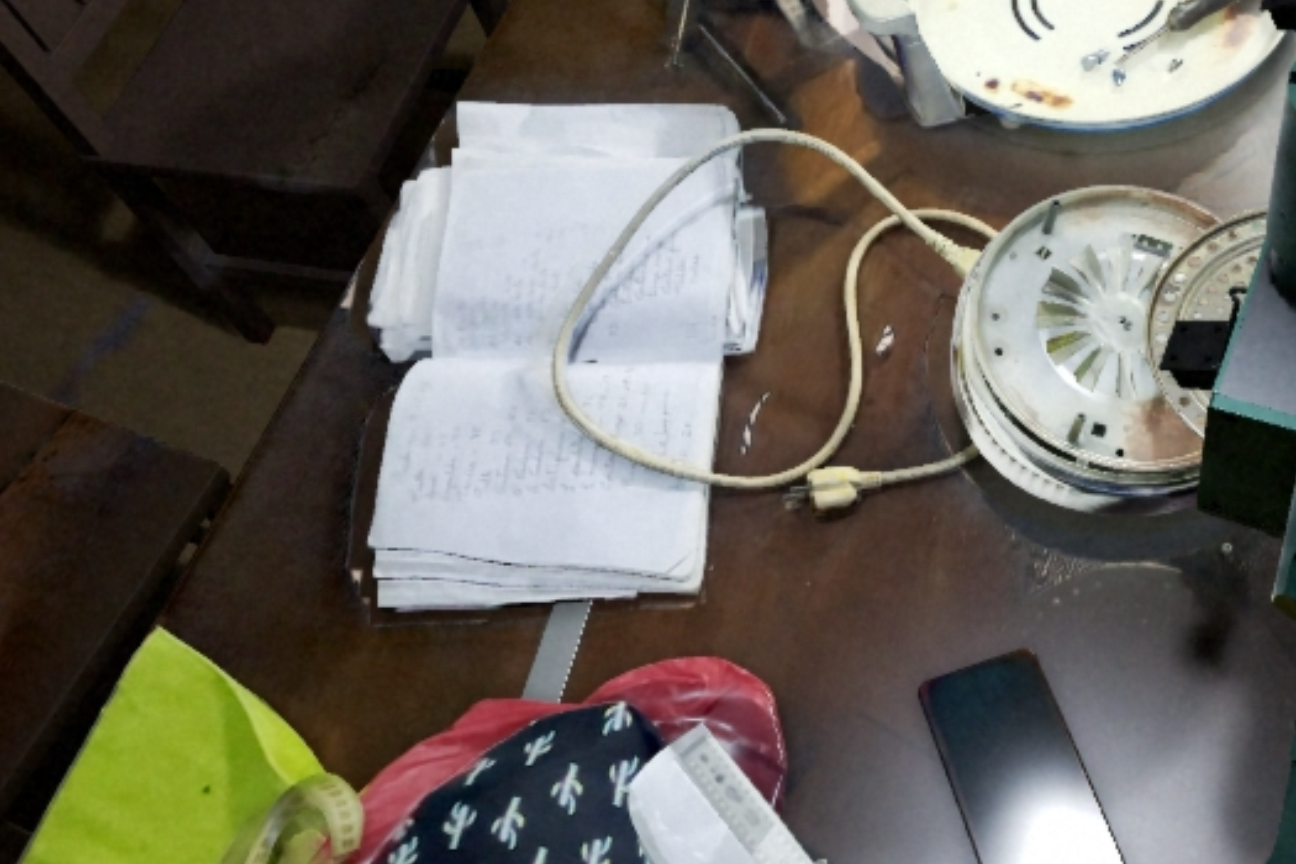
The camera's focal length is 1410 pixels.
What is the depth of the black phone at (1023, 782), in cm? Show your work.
Physical size ~ 7.4 cm
Edges: (958, 807), (1082, 760)
Apparent size = sqrt((1082 - 958)**2 + (807 - 760)**2) = 133 px
Distance = focal length * physical size / apparent size = 1410 * 7.4 / 133 = 78.5 cm
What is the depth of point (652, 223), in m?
1.034
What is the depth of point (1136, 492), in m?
0.799
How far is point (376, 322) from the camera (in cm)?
105.5
